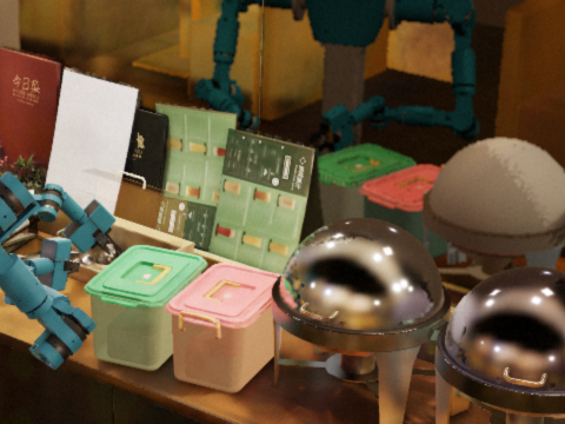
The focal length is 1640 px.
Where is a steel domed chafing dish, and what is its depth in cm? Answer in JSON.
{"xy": [389, 299], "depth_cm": 404.5}
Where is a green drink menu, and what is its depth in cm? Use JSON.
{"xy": [273, 192], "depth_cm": 477.5}
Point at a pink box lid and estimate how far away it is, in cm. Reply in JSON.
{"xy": [226, 297], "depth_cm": 436.3}
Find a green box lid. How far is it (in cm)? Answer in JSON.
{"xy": [147, 265], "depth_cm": 454.2}
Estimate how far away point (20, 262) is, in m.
3.92
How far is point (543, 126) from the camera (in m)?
4.22
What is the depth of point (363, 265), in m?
4.06
